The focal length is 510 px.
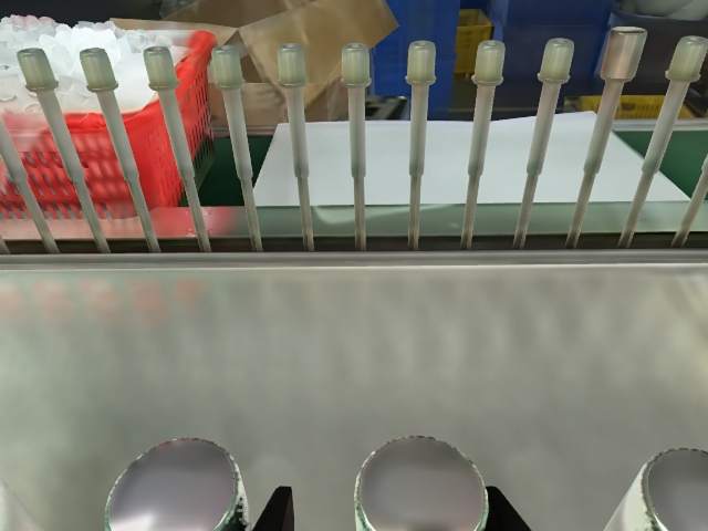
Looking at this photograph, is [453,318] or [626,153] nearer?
[453,318]

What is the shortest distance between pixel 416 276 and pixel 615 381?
0.611 feet

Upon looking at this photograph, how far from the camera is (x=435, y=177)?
761mm

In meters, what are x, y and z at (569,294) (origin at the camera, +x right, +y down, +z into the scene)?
(0.192, 0.026, 0.456)

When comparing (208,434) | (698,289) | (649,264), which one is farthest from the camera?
(649,264)

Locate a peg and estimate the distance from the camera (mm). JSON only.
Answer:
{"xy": [95, 75], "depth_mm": 394}

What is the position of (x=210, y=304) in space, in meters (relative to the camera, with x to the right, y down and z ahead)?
(-0.128, 0.035, 0.455)

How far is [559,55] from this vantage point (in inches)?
15.05

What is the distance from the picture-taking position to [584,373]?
1.260 ft

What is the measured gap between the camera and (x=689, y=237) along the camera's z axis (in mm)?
510

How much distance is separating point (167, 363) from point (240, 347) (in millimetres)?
57

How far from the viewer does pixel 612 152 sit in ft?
2.610

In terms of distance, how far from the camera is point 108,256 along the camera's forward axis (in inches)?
19.46

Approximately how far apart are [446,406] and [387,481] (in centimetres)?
27.8

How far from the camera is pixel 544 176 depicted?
0.753m

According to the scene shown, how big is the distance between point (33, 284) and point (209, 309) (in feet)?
0.591

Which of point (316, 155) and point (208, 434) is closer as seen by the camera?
point (208, 434)

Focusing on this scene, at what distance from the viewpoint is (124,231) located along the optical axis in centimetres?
55.0
